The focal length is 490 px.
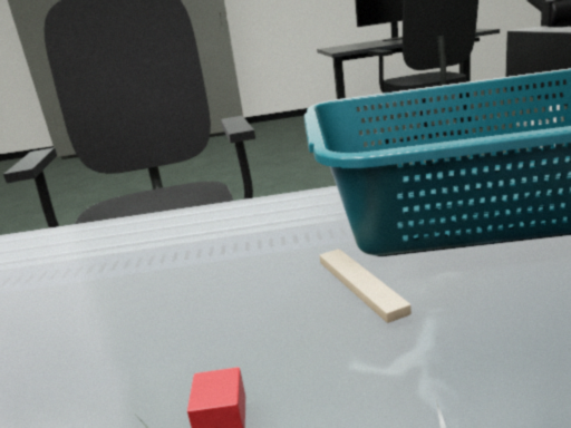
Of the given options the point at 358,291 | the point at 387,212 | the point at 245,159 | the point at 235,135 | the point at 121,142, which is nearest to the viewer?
the point at 358,291

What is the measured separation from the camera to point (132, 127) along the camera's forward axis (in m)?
1.604

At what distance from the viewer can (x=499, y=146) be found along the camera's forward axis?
31.0 centimetres

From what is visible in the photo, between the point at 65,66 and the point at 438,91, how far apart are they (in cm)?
136.5

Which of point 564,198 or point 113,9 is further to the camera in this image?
point 113,9

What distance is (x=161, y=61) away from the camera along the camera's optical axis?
1.583 m

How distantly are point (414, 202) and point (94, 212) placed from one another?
4.559ft

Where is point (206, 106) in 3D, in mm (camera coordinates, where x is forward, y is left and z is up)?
(1636, 262, 359)

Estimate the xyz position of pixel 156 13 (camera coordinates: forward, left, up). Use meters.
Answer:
(1.554, 0.408, 0.634)

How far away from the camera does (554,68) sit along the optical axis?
0.606 m

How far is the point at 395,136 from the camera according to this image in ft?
1.731

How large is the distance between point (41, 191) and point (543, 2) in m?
1.304

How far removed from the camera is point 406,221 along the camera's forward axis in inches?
13.93

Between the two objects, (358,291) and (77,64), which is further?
(77,64)

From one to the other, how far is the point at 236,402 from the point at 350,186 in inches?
6.75

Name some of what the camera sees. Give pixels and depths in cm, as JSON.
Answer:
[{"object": "pale wooden slat", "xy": [336, 263], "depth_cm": 36.4}, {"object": "teal basket", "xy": [395, 200], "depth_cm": 34.4}]

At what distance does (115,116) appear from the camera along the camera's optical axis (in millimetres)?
1588

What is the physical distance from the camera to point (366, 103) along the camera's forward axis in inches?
20.59
